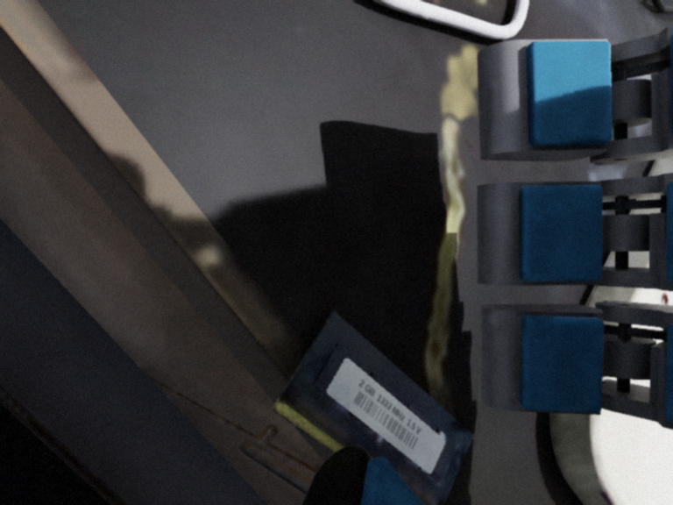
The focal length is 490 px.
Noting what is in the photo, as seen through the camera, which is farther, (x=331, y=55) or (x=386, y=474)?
(x=331, y=55)

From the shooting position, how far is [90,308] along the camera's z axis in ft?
2.453

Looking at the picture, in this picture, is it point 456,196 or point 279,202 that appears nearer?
point 279,202

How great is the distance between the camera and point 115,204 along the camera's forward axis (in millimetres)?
128

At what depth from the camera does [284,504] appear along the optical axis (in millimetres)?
748

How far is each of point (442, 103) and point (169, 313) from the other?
27.6cm

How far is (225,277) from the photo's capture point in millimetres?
120

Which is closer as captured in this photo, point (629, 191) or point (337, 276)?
point (629, 191)

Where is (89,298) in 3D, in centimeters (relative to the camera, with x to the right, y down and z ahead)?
(-33.5, 6.3, 66.7)

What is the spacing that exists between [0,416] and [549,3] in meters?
0.617

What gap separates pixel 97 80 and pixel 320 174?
58 millimetres

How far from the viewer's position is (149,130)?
11.2 centimetres

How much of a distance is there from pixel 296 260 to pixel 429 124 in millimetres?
69

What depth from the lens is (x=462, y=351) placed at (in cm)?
16.3

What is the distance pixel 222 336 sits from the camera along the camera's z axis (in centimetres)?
14.5

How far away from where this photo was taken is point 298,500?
0.595 m

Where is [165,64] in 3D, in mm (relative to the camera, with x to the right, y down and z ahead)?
(-40, -44, 116)
